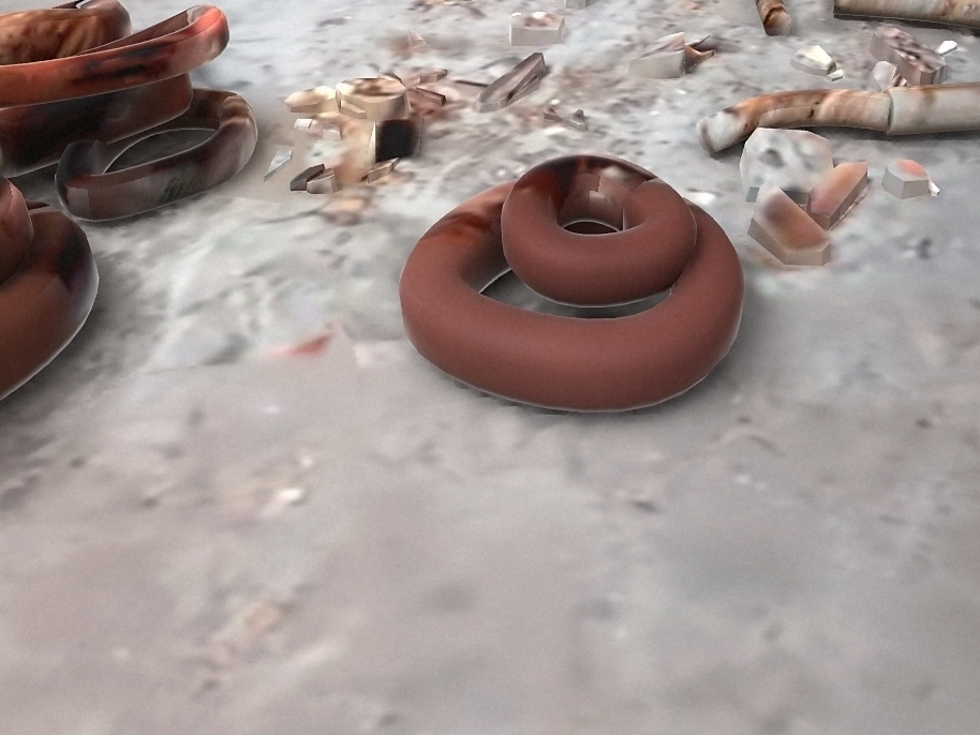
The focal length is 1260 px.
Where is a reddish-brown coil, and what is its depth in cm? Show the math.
Position in the image: (518, 226)
Opposite edges: (404, 263), (742, 299)
Size in the image = sqrt((742 - 404)^2 + (299 - 263)^2) = 340 px
Physical size ≈ 4.6 cm
Depth = focal length * physical size / size in the image = 1260 * 4.6 / 340 = 17.0 cm
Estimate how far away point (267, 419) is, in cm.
16.8
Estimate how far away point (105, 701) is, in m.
0.135
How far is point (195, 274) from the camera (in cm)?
19.3
